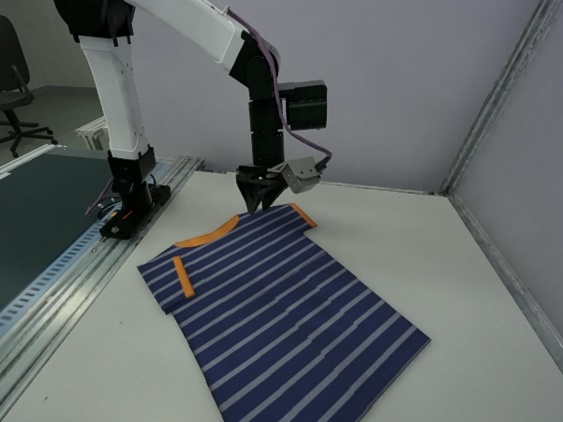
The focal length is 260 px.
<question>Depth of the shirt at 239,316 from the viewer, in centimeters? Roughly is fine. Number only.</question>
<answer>40</answer>
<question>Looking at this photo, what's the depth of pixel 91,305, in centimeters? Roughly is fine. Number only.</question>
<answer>40</answer>
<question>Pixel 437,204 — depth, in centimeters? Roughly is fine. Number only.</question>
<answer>70</answer>
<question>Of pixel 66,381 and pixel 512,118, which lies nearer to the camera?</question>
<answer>pixel 66,381</answer>
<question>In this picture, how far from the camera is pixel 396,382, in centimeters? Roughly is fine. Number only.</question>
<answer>36</answer>
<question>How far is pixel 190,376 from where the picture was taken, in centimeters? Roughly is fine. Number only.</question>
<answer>33</answer>
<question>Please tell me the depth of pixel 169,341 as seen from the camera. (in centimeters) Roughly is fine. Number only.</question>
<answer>37</answer>
